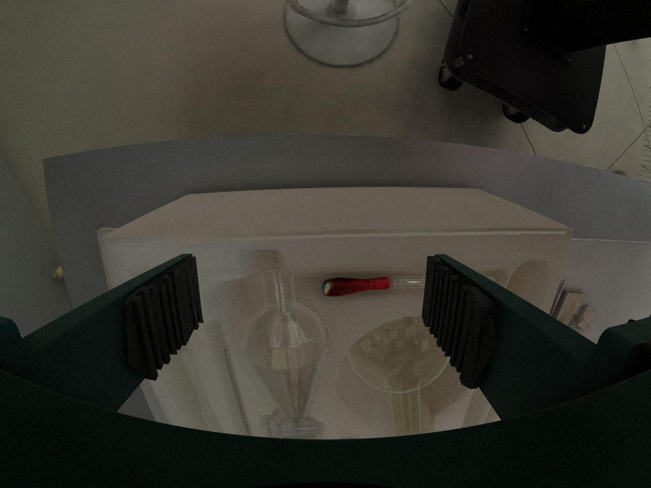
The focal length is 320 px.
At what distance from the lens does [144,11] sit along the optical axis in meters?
0.825

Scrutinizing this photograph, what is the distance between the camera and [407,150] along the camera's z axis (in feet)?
1.033

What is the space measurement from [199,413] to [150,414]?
337 mm

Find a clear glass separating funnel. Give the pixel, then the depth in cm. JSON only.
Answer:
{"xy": [280, 338], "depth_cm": 17.6}

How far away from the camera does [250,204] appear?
0.248 m

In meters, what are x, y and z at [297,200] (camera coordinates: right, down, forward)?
(-0.023, -0.036, 0.255)

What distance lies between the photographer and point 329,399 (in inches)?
8.36

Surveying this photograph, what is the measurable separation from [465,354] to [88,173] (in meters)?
0.431

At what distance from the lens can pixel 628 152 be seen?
99.7 cm

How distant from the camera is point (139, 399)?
44.3 centimetres

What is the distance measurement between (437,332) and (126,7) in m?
1.440

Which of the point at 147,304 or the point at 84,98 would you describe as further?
the point at 84,98

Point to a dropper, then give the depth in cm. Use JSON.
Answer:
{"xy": [408, 283], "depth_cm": 18.0}

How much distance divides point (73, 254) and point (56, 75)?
121.3cm

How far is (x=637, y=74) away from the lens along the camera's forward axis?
0.853 meters

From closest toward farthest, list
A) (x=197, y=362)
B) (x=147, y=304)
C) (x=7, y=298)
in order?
(x=147, y=304) → (x=197, y=362) → (x=7, y=298)

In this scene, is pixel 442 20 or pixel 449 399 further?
pixel 442 20

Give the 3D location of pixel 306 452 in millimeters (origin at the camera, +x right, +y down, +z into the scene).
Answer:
(-1, 12, 15)

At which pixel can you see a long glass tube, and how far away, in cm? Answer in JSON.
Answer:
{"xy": [229, 364], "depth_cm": 19.9}

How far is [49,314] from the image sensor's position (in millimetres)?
922
